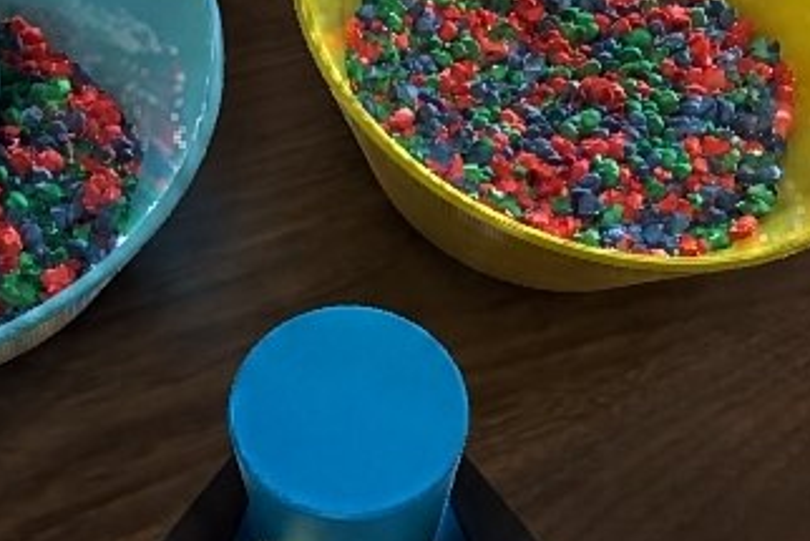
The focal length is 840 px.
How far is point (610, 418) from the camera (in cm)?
25.4
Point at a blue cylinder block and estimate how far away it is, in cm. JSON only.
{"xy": [373, 484], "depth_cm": 9.7}
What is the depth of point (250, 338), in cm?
25.0
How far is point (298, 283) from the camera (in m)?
0.259
